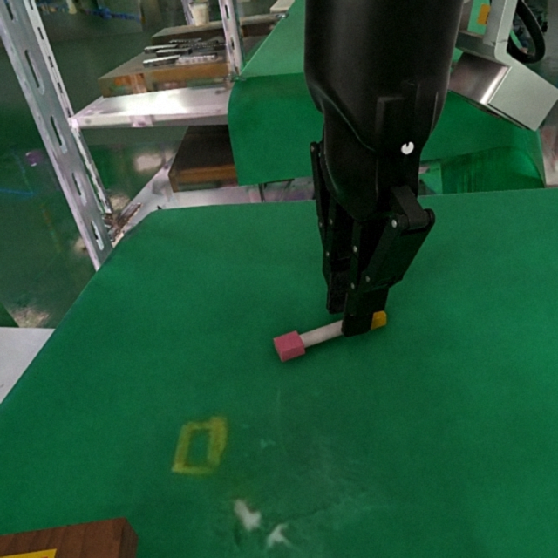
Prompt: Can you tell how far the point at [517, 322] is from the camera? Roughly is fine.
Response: 0.35m

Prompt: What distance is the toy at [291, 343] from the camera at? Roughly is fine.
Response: 0.35m

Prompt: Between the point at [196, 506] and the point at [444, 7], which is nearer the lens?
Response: the point at [444, 7]

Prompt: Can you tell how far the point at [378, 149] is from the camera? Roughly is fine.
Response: 0.24m

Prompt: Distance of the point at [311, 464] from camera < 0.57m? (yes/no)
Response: yes

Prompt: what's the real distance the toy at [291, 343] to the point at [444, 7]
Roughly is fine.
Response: 0.22m

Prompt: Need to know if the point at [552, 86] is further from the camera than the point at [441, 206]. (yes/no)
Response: no

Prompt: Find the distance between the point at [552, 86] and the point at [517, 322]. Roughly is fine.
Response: 0.16m

